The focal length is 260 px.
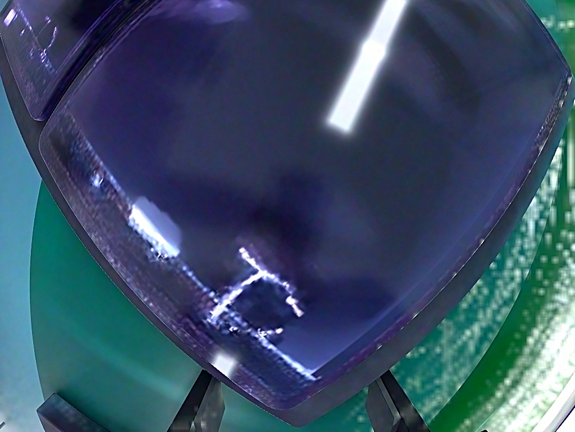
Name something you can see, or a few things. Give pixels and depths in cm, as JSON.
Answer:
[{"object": "dark purple rectangular panel", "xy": [232, 143], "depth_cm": 7.3}]

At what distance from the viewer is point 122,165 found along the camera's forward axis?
0.074m

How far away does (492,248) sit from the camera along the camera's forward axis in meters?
0.086

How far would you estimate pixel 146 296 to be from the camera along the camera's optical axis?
0.079 meters

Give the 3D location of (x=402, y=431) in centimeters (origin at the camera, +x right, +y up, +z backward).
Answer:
(4.6, -8.7, -7.0)

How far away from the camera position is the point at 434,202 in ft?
0.247

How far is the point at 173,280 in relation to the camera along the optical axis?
3.07 inches

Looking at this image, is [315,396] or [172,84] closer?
[172,84]

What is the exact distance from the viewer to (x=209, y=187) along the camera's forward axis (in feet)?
0.245

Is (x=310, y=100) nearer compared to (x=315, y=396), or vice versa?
(x=310, y=100)

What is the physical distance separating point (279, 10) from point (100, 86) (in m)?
0.071

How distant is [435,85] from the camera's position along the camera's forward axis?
0.071 meters

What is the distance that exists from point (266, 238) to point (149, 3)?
104mm

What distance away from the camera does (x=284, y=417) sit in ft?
0.309

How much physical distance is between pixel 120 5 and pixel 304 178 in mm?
109

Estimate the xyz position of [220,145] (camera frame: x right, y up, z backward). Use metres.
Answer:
(-0.020, 0.021, -0.073)

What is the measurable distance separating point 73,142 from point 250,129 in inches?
2.86
